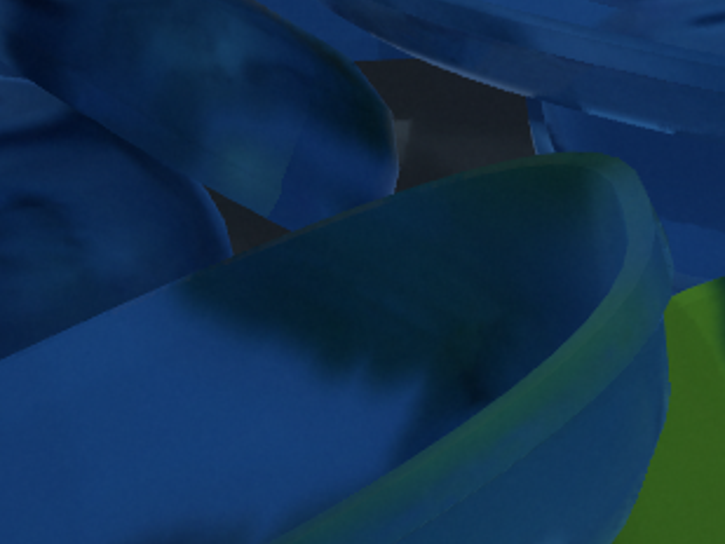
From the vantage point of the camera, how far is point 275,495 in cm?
16.5

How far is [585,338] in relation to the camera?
0.12 meters

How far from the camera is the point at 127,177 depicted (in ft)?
0.67

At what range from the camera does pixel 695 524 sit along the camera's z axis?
174 mm

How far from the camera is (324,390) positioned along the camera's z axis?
0.17m

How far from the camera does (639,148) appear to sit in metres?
0.23

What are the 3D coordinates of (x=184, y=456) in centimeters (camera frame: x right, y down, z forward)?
(-1.5, 1.6, 17.0)

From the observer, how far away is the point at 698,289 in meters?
0.17

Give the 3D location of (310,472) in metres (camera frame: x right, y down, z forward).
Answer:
(-0.004, 0.017, 0.164)

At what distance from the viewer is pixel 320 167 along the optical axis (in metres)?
0.22

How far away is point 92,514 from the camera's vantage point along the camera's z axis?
17.1 cm
